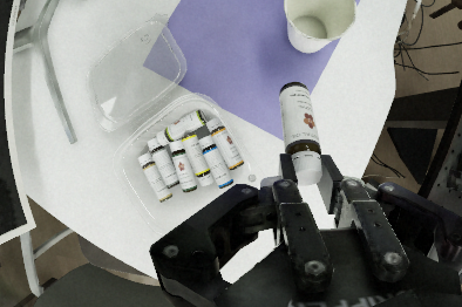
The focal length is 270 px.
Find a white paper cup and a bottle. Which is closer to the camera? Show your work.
White paper cup: at (313, 27), depth ≈ 37.6 cm
Bottle: at (306, 144), depth ≈ 16.3 cm
Depths: 16.3 < 37.6
Closer to the camera: bottle
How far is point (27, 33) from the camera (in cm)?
36.6
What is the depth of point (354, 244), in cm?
8.8
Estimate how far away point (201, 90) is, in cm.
39.1
